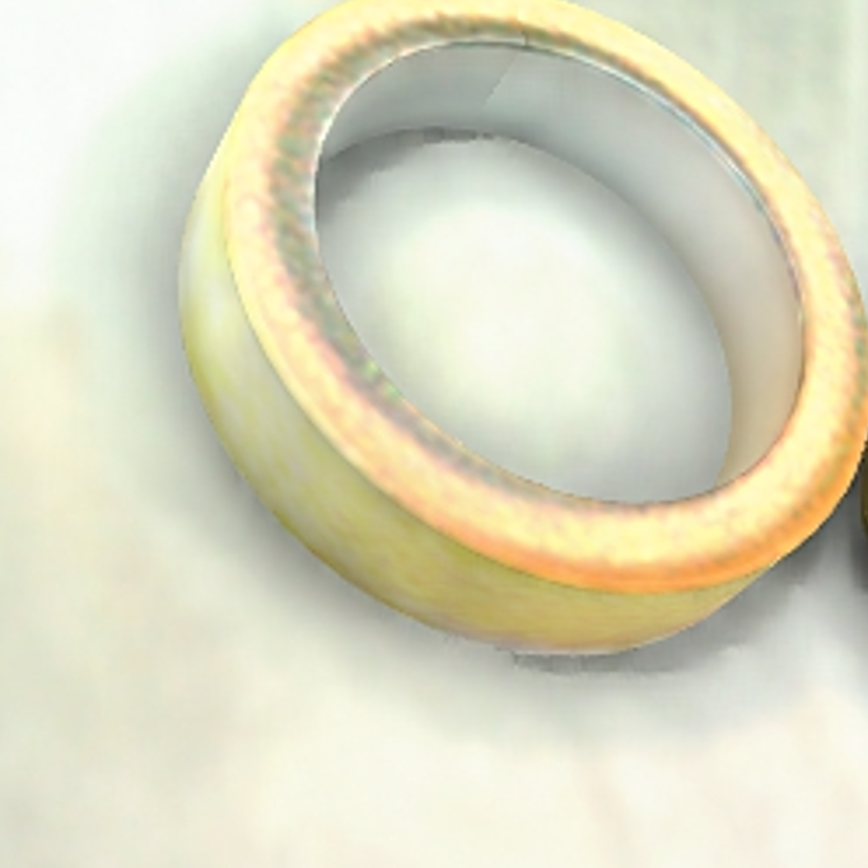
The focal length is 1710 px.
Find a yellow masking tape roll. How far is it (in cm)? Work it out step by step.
Position in the image: (390, 530)
Opposite edges: (262, 66), (766, 570)
Apparent size = √((766 - 262)² + (570 - 66)²) = 713 px
Physical size ≈ 9.2 cm
Depth = focal length · physical size / apparent size = 1710 · 9.2 / 713 = 22.1 cm
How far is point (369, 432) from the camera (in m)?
0.20
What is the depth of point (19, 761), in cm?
18.4
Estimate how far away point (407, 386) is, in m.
0.23
